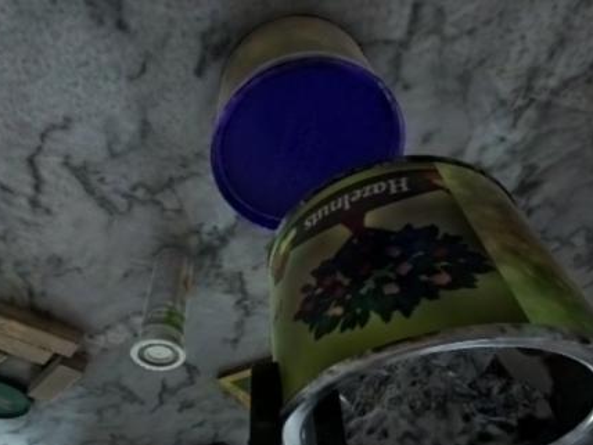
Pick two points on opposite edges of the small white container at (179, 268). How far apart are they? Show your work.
True size ~ 2.7 cm
Opposite edges: (148, 291), (188, 297)
Size in pixels = sqrt((188 - 148)**2 + (297 - 291)**2) = 40 px
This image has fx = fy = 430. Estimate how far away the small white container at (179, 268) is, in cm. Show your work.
Depth = focal length * true size / size in pixels = 430 * 2.7 / 40 = 29.0 cm
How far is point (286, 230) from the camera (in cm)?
13.4
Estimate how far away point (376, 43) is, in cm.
22.6
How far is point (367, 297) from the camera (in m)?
0.092
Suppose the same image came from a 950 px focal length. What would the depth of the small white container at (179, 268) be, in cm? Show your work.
Depth = focal length * true size / size in pixels = 950 * 2.7 / 40 = 64.1 cm
